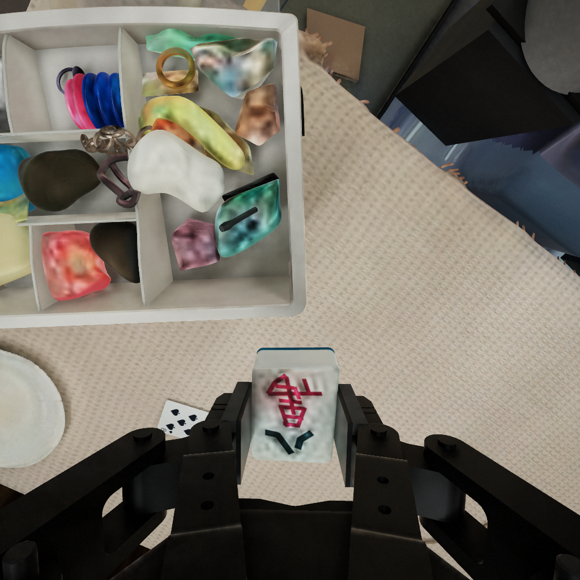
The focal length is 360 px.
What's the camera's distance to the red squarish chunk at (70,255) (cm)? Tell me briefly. 20.0 cm from the camera.
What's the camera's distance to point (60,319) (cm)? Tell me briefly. 19.2 cm from the camera.
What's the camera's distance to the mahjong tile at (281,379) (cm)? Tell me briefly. 13.8 cm from the camera.
